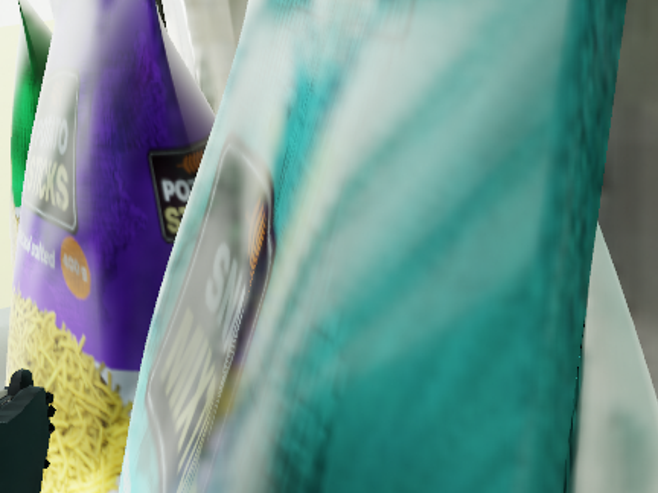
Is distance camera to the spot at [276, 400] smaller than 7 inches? yes
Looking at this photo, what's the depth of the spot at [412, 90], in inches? around 2.6 inches
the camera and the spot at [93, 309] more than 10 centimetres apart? yes
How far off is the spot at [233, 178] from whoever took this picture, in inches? around 6.2 inches
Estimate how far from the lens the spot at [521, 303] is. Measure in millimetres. around 53 millimetres
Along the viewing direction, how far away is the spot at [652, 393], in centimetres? around 9.0 centimetres
